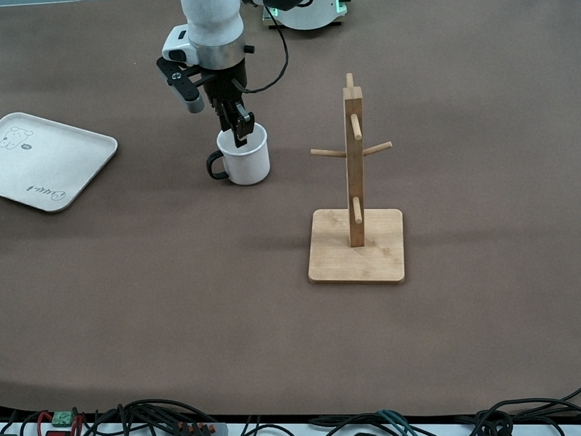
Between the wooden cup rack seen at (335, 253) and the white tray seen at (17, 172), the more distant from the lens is the white tray.
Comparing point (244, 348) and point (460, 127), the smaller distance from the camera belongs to point (244, 348).
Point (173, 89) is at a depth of 43.5 inches.
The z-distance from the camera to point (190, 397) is 41.5 inches.
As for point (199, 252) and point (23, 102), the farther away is point (23, 102).
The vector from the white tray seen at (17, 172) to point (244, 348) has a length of 26.0 inches.
